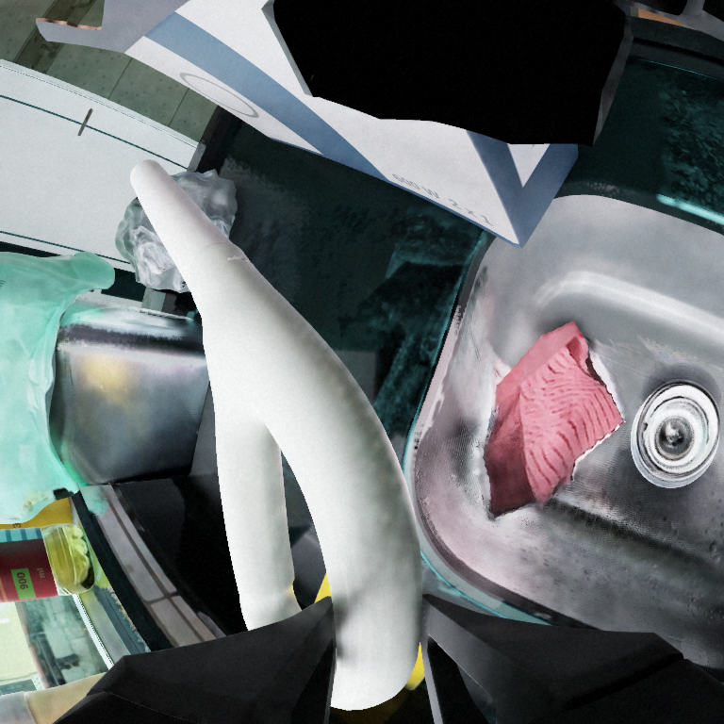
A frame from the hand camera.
**Question:** Now find how far the white loop handle at pixel (338,437) is from the red-labelled bottle at pixel (33,571). Use mm. Digits only.
**Answer:** 381

**Question:** Depth of the pink cloth at pixel (552,416) minus depth of the white loop handle at pixel (338,437) in mm? Digits only.
**Answer:** 218

**Question:** What's the camera depth reading for the red-labelled bottle at pixel (33,571) in mm? Digits only.
**Answer:** 199

**Question:** Give the depth of the spot at pixel (677,255) relative to the camera. Use mm. Digits only.
**Answer:** 206

**Question:** Please tell me the depth of the spot at pixel (613,419) as seen from the camera. Use mm. Digits only.
**Answer:** 281

**Question:** From this vantage point, how far off is the spot at pixel (240,417) in mm? Digits only.
**Answer:** 106

**Question:** Is the spot at pixel (288,106) nearer to the point the photo was taken from than the spot at pixel (353,313)?
**Answer:** yes

